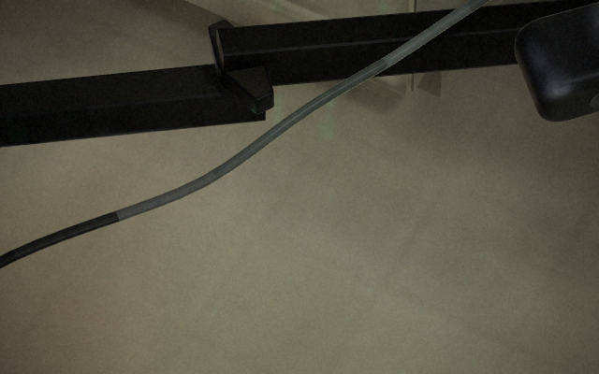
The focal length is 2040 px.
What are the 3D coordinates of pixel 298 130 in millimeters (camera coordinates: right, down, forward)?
(-2, -64, 2308)

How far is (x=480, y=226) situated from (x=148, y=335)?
381mm

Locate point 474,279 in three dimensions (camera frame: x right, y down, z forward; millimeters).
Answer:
(189, 99, 2196)

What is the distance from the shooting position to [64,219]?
2.250 meters

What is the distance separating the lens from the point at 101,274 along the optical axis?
2211mm

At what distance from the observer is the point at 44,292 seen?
2.200m

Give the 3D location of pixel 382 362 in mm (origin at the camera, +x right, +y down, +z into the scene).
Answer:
(87, 184, 2144)

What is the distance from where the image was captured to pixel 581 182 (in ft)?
7.415

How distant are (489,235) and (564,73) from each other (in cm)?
146.9

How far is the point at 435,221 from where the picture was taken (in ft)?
7.341

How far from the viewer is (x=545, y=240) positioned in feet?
7.284

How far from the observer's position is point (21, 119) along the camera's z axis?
90.6 cm

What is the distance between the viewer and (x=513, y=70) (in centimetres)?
234.6

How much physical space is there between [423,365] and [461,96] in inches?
13.74

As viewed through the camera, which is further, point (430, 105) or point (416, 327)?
point (430, 105)

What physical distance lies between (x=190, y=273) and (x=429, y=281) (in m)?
0.257

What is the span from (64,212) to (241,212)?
0.641 ft

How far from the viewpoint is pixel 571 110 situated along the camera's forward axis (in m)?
0.779

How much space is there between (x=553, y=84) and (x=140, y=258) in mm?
1485
